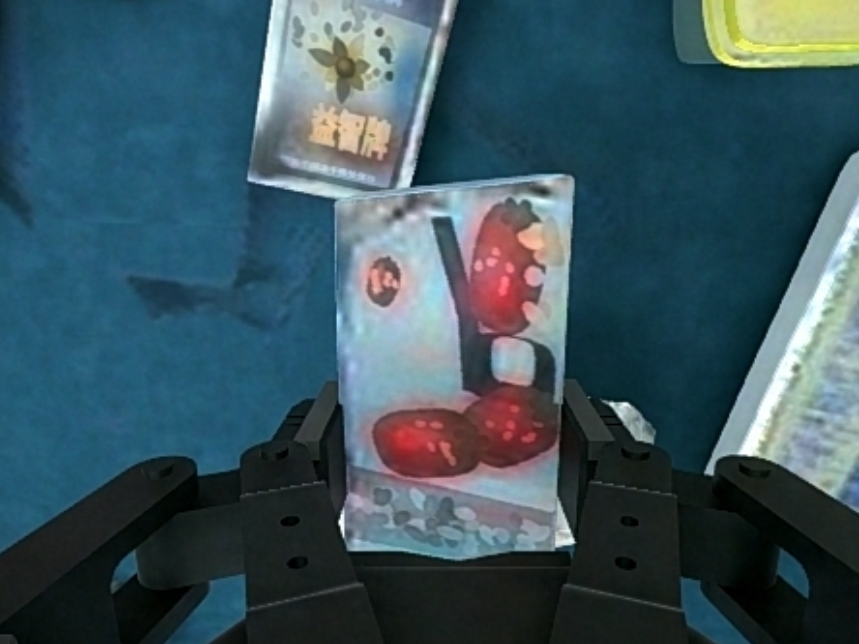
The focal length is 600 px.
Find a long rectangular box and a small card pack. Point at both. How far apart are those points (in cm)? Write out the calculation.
Long rectangular box: pixel (438, 416), depth ≈ 13.3 cm
Small card pack: pixel (347, 70), depth ≈ 21.4 cm
Offset across the image ≈ 11.5 cm
Depth offset = 21.4 - 13.3 = 8.1 cm
Straight-line distance = √(offset across the image² + depth offset²) = √(11.5² + 8.1²) = 14.1 cm
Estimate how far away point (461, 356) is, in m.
0.130
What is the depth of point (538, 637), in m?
0.068
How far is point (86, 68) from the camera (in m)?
0.248
